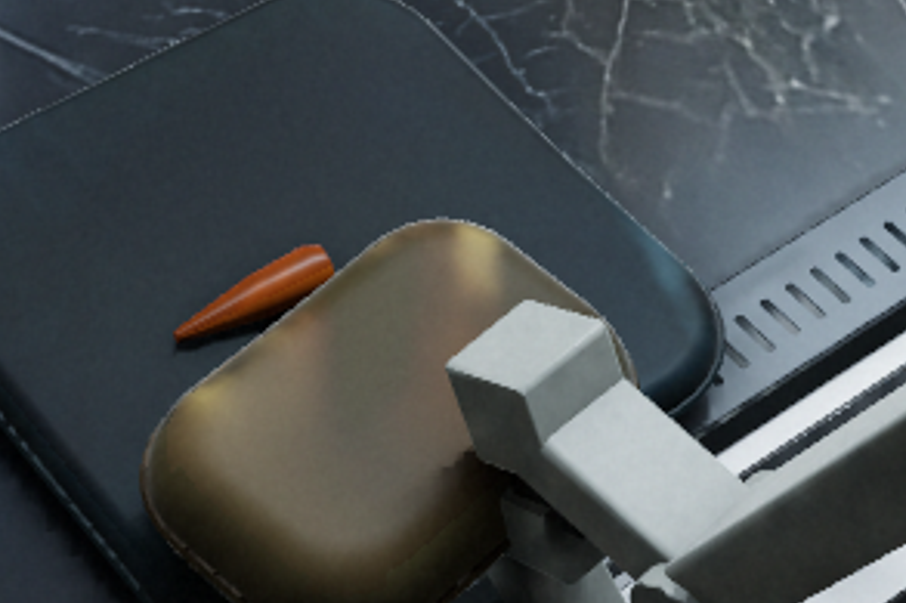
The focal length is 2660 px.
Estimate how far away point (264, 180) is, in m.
0.84
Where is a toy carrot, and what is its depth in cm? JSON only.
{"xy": [248, 301], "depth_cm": 79.5}
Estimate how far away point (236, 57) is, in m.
0.88
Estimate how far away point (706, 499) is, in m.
0.68
